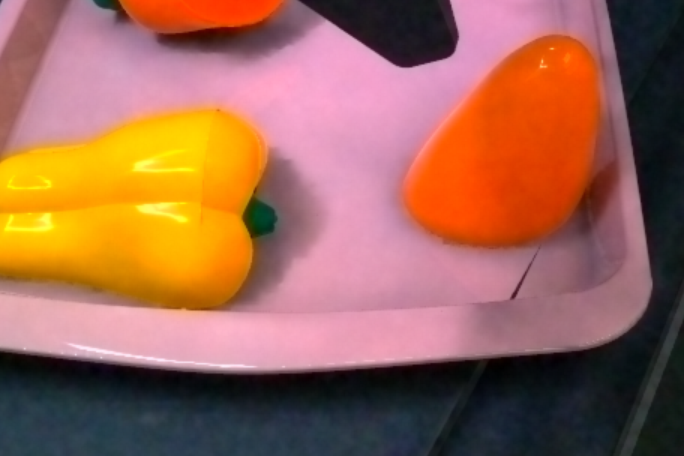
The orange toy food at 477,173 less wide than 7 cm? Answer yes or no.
yes
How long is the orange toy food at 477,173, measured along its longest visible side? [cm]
4.6 cm
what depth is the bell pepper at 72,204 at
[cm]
25.1 cm
